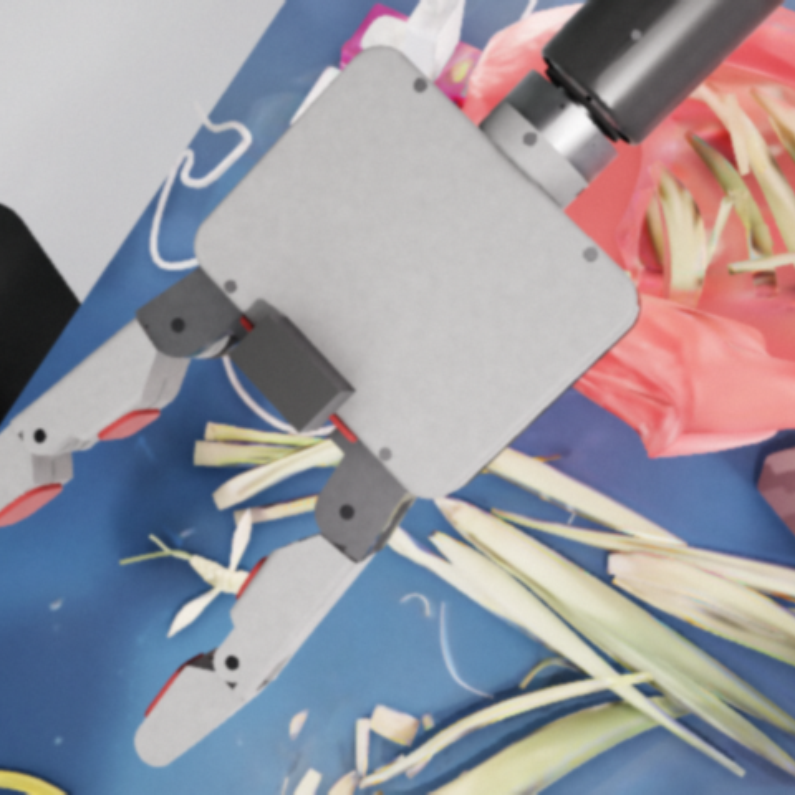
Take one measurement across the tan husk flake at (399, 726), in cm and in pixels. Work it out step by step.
Real size ≈ 2.8 cm
Endpoints: (371, 715), (415, 733)
Size in the image = sqrt((415 - 371)^2 + (733 - 715)^2) = 48 px
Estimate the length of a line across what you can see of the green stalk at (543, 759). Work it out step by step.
Real size ≈ 2.9 cm
Endpoints: (529, 734), (555, 779)
Size in the image = sqrt((555 - 529)^2 + (779 - 734)^2) = 52 px
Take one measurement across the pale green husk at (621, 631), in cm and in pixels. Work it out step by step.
Real size ≈ 3.4 cm
Endpoints: (607, 653), (639, 607)
Size in the image = sqrt((639 - 607)^2 + (653 - 607)^2) = 56 px
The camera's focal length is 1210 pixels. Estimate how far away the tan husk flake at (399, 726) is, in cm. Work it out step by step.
Distance = focal length * real size / size in the image = 1210 * 2.8 / 48 = 70.6 cm
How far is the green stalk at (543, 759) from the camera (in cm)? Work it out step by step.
Distance = focal length * real size / size in the image = 1210 * 2.9 / 52 = 67.5 cm
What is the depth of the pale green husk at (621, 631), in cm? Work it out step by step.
Distance = focal length * real size / size in the image = 1210 * 3.4 / 56 = 73.5 cm
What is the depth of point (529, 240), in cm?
44.1
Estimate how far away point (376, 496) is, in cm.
46.2
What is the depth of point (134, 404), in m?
0.49
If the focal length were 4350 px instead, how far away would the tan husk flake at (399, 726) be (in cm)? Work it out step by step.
Distance = focal length * real size / size in the image = 4350 * 2.8 / 48 = 253.8 cm
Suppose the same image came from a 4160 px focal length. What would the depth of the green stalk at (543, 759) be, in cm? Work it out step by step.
Distance = focal length * real size / size in the image = 4160 * 2.9 / 52 = 232.0 cm
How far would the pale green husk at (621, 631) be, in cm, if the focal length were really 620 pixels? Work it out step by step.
Distance = focal length * real size / size in the image = 620 * 3.4 / 56 = 37.6 cm
